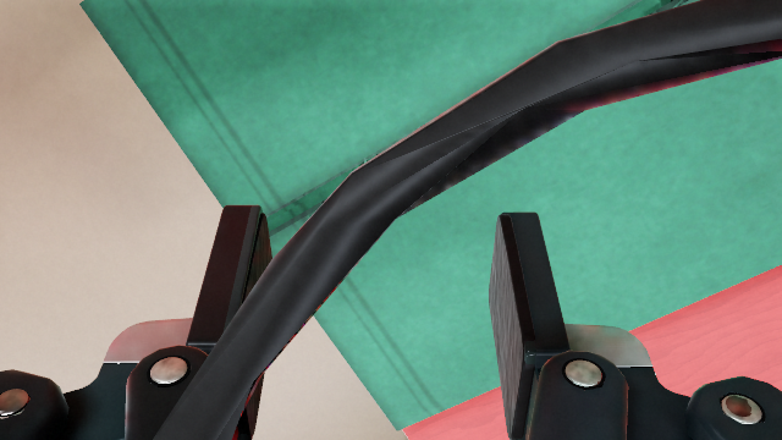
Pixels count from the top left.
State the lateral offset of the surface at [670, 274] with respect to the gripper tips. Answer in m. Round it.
It comes to 0.09 meters to the right.

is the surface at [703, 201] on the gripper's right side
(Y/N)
Y

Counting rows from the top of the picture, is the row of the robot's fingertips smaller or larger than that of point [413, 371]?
The row number is smaller for the robot's fingertips.

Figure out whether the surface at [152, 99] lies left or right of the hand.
Left, that's it.

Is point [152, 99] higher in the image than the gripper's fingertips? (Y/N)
Y.

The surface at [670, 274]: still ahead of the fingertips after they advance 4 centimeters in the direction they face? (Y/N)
Y

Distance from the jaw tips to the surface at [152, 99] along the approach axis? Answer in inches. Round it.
Around 4 inches to go.

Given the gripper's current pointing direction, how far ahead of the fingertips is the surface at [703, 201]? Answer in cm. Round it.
About 7 centimeters, forward only.

